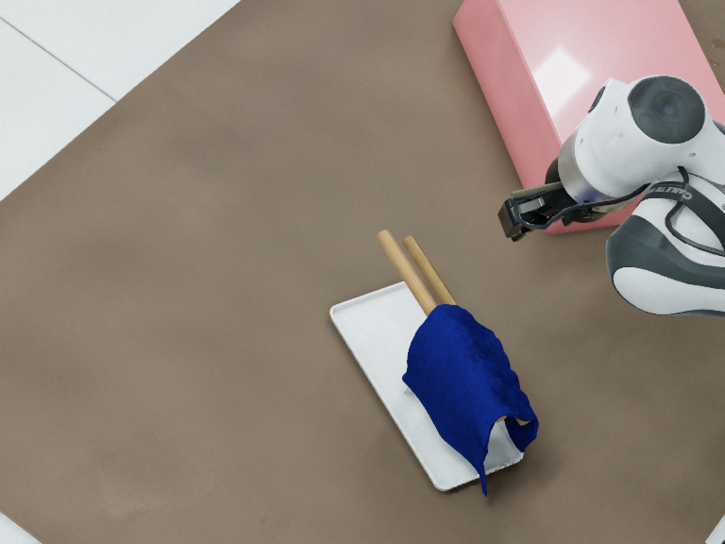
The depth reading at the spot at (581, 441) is 2.76 metres.
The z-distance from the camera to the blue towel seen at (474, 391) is 2.59 metres.
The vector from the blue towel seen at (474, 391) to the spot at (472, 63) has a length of 0.56 metres.
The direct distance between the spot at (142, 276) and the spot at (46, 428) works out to 0.22 metres.
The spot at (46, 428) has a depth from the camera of 2.62 metres.
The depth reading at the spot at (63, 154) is 2.82 metres.
